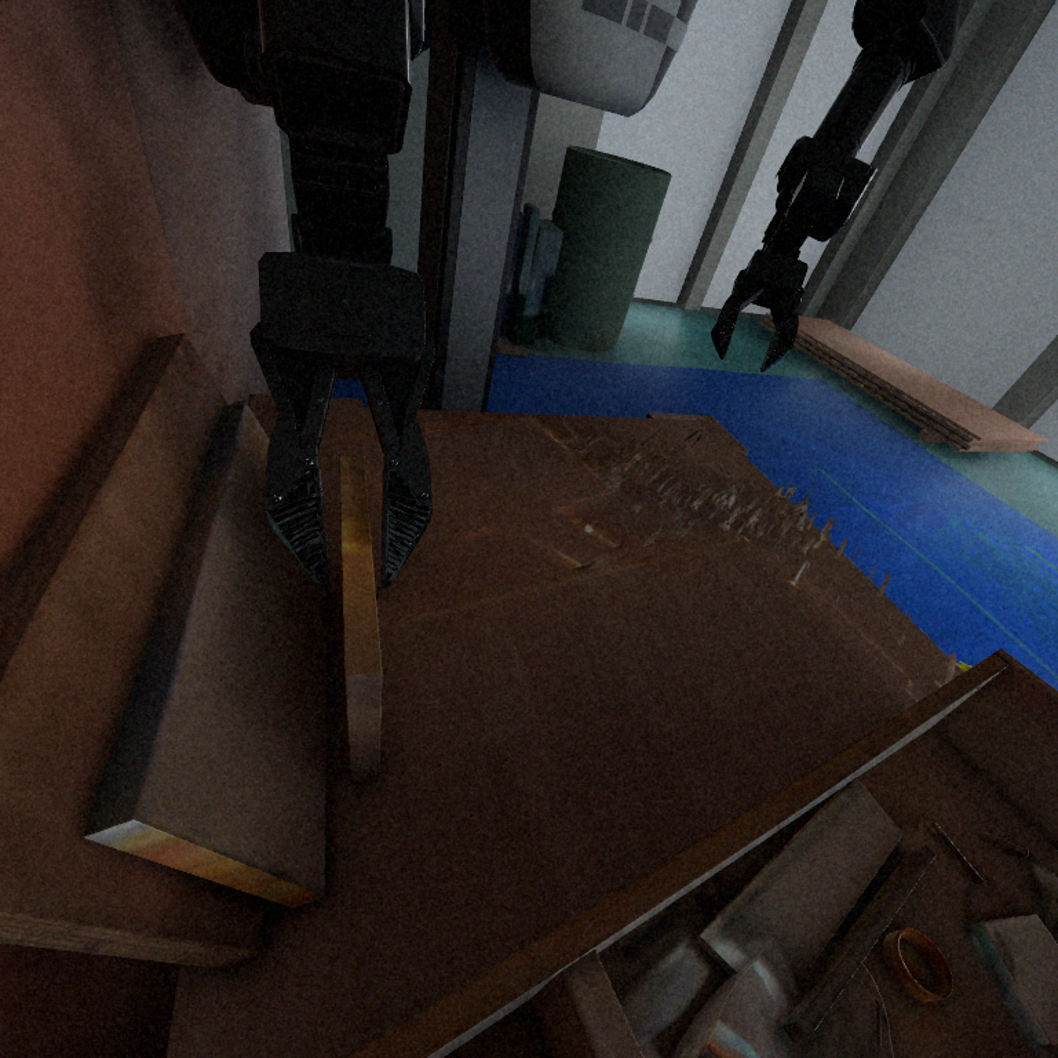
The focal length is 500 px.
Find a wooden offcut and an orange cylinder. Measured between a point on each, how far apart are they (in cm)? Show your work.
Wooden offcut: at (361, 576), depth ≈ 25.5 cm
Orange cylinder: at (904, 948), depth ≈ 26.6 cm
Offset across the image ≈ 35.1 cm
Depth offset = 26.6 − 25.5 = 1.1 cm
Straight-line distance = √(offset across the image² + depth offset²) = √(35.1² + 1.1²) = 35.1 cm
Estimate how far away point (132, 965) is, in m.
0.242
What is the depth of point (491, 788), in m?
0.297
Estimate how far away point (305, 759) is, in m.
0.261
